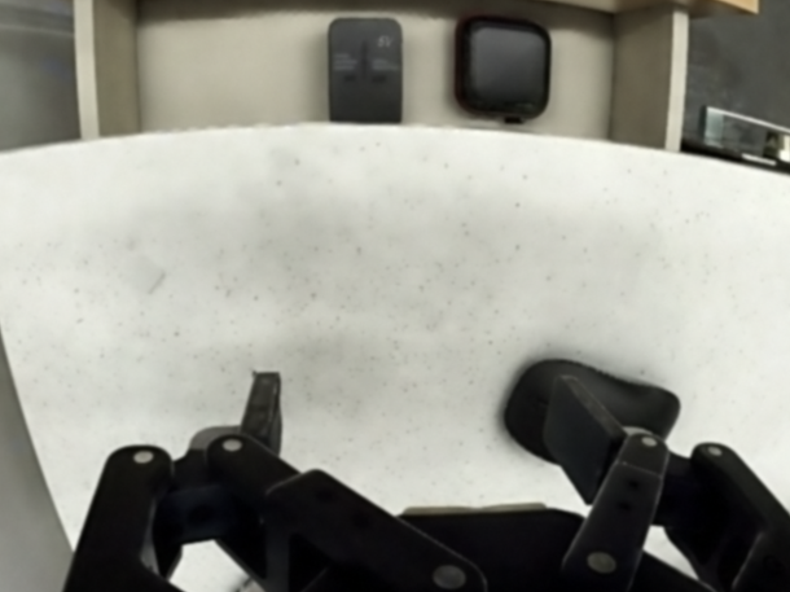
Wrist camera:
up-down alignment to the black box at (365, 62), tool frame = Up 127 mm.
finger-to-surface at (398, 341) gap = 106 mm.
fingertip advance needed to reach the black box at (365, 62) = 211 mm.
